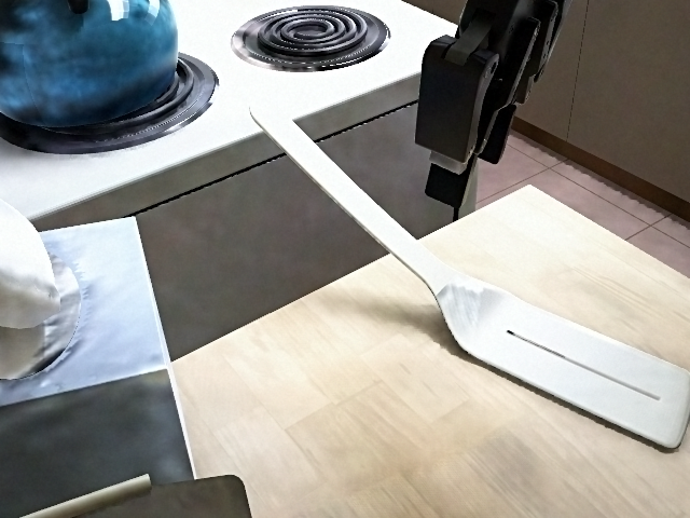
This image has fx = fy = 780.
point-to-point distance the white spatula at (x=564, y=371)–the spot at (x=458, y=203) (mm):
133
distance from camera to the spot at (x=290, y=12) (mm):
919
the spot at (x=454, y=214) distance from viewpoint (mm):
954
greater camera distance (the spot at (x=608, y=93), the white spatula at (x=564, y=371)):
spot at (x=608, y=93)
